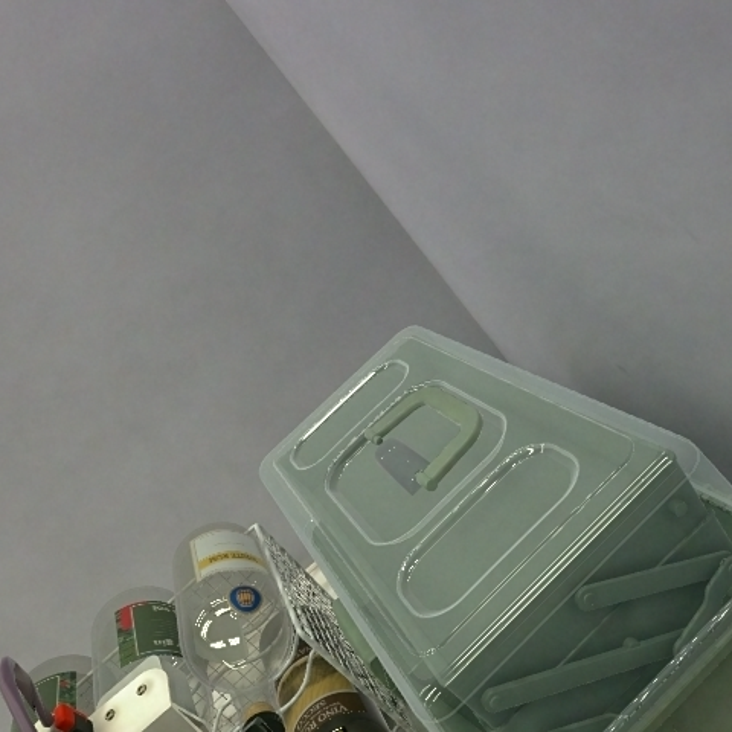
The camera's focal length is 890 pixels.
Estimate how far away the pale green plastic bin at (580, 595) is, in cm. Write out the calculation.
Actual size ≈ 19.5 cm
Edges: (413, 712), (680, 436)
Size in the image = √((680 - 413)² + (712 - 436)²) = 384 px
Depth = focal length · actual size / size in the image = 890 · 19.5 / 384 = 45.2 cm
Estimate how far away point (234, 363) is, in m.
0.965
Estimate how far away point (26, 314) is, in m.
0.894
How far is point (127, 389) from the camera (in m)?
0.939
